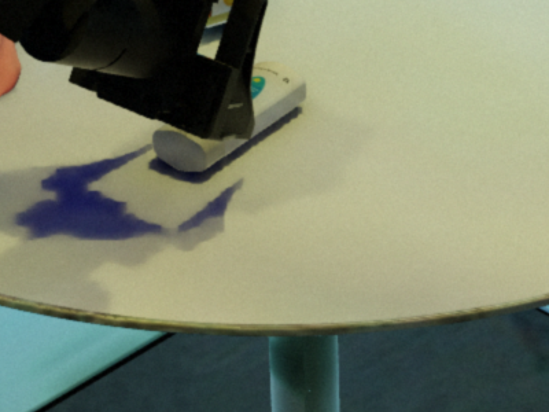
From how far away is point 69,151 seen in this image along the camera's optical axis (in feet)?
6.84

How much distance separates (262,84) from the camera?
6.889ft

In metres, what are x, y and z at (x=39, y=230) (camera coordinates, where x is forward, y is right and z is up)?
(1.999, -0.156, -0.016)

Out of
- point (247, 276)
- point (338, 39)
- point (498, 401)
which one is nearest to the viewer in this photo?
point (247, 276)

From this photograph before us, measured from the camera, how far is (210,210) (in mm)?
2015

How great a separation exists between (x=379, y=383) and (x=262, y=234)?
1674 millimetres

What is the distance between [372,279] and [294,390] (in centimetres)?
52.5

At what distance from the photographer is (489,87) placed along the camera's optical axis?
2148 mm

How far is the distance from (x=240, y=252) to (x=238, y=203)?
0.196ft

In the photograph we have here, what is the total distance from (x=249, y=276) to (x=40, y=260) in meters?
0.14

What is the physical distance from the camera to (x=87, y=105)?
2139 millimetres

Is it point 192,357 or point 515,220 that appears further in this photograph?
point 192,357

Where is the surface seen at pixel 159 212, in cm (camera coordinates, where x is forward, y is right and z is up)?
(201.5, -7.6, -0.4)

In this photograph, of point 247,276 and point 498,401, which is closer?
point 247,276

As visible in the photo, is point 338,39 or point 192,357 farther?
point 192,357

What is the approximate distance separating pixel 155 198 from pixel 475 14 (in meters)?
0.34

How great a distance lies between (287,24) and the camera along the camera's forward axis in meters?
2.23

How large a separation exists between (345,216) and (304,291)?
9.4 cm

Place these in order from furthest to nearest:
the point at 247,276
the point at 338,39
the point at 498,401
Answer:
the point at 498,401, the point at 338,39, the point at 247,276

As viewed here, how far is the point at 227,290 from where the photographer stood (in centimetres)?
193.2

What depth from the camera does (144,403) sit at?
3628 millimetres

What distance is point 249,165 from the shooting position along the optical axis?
2063mm

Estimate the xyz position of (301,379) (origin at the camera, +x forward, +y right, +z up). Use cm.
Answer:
(244.5, 2.2, -14.1)
